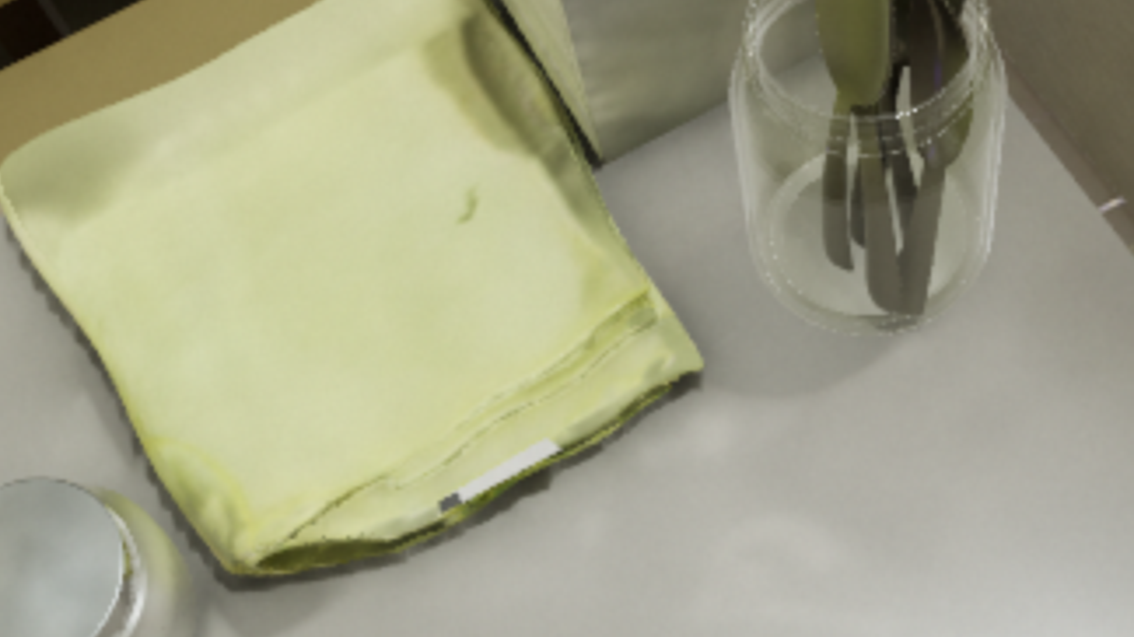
estimated width of the yellow green cloth ... 18 cm
